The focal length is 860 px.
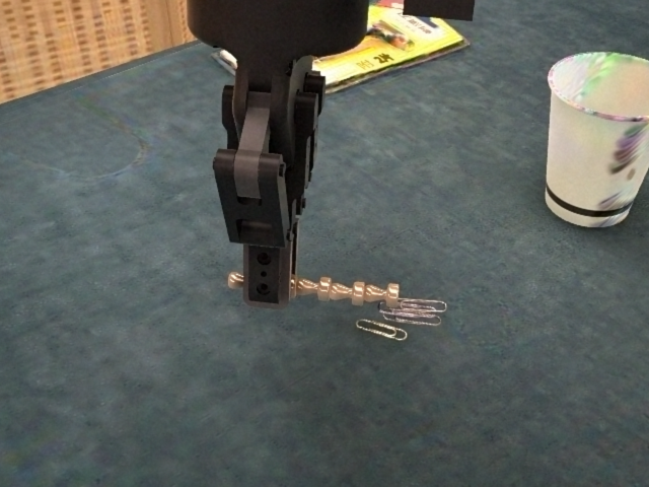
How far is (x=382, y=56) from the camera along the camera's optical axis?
0.69 meters

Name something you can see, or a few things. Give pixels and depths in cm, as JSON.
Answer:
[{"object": "beaded rod", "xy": [353, 293], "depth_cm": 41.0}, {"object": "white paper cup", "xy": [615, 137], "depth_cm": 48.4}]

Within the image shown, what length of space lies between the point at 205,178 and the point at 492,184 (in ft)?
0.63

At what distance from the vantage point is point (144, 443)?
414 millimetres

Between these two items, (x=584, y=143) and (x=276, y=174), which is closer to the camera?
(x=276, y=174)

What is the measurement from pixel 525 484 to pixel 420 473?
49 mm

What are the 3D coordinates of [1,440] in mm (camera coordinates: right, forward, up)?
(-154, 416, -94)

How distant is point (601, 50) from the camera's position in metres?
0.72

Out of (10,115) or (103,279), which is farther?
(10,115)

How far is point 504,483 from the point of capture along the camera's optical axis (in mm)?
396

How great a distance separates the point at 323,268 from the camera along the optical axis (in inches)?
20.05

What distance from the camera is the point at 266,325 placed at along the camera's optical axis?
0.47 metres

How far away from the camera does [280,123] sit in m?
0.34

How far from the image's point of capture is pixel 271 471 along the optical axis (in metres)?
0.40

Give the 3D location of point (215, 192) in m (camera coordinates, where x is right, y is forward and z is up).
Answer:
(-0.071, 0.566, 0.034)

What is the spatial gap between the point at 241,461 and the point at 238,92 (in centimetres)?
17.6

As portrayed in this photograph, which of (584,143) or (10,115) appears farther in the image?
(10,115)

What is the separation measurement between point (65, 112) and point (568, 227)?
0.37 meters
